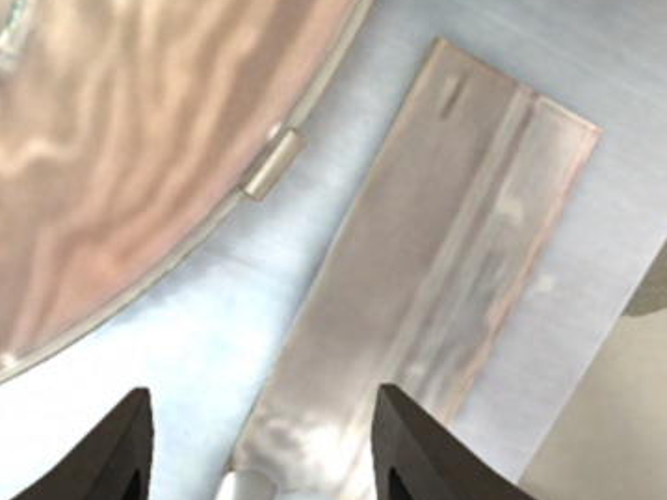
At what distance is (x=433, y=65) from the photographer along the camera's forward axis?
0.25 m

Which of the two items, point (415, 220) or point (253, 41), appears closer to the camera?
point (253, 41)

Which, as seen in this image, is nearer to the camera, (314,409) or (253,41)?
(253,41)

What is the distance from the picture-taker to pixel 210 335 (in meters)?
0.26

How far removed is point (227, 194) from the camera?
0.17m

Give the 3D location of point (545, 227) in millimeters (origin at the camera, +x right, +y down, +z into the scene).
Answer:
(91, -9, 287)

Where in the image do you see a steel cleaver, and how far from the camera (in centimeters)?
(443,214), 27.0 centimeters

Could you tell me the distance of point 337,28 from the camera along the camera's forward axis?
17.2 cm

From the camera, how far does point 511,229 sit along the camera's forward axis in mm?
282

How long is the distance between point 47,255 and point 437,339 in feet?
0.59

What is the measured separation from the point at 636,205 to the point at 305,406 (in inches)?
6.86

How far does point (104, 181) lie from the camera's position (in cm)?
16.5

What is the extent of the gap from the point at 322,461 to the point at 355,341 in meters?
0.06

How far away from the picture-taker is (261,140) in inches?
6.83

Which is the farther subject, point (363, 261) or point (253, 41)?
point (363, 261)

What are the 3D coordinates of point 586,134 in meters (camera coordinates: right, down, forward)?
(0.105, -0.048, 0.282)

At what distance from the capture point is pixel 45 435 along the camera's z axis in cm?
25.5

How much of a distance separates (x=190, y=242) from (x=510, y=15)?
0.17m
